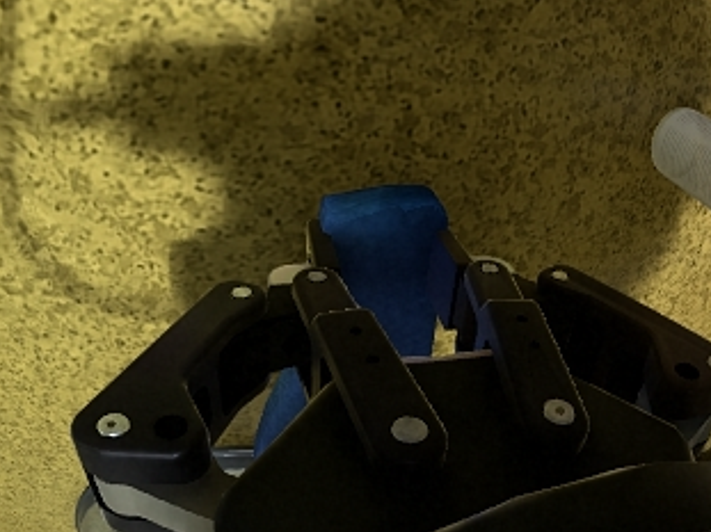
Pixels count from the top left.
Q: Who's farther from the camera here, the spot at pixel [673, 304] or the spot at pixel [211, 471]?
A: The spot at pixel [673, 304]
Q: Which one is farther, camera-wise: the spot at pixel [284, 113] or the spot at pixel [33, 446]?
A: The spot at pixel [33, 446]
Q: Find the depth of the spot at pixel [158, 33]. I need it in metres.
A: 0.158 m
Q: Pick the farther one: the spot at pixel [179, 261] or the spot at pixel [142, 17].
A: The spot at pixel [179, 261]
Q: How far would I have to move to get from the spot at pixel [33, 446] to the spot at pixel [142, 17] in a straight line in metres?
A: 0.260 m
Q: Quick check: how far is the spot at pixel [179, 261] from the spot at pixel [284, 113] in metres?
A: 0.077 m
